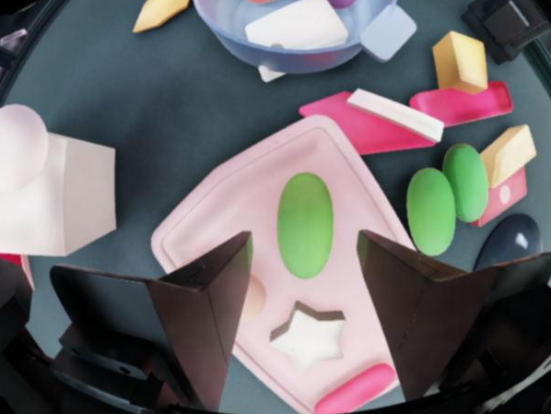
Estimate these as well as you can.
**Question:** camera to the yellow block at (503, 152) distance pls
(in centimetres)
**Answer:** 13.0 centimetres

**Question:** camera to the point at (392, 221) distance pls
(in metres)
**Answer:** 0.149 metres

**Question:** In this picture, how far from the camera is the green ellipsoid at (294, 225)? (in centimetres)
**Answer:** 13.2 centimetres

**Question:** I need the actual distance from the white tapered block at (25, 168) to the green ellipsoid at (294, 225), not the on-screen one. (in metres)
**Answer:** 0.136 metres

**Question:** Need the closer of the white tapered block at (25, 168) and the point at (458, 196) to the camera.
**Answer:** the white tapered block at (25, 168)

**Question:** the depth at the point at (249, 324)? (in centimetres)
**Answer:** 16.4 centimetres

